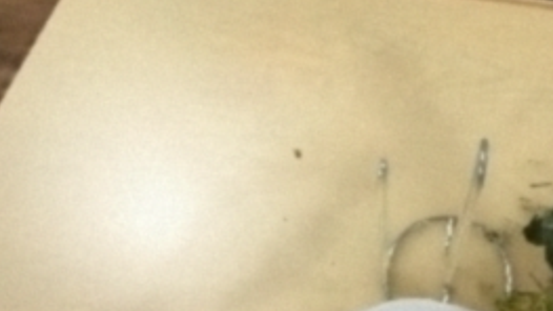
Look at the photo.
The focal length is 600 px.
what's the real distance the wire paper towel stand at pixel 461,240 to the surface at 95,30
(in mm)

That's roughly 547 millimetres.

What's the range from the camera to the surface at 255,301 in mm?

Estimated at 618 millimetres.

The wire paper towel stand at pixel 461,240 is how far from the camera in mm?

I'd estimate 446 millimetres.

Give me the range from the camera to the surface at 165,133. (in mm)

I'd say 720 millimetres.

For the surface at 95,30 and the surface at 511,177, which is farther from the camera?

I think the surface at 95,30.

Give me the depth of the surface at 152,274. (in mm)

About 649 millimetres.

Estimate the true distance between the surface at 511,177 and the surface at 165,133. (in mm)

They're about 388 millimetres apart.

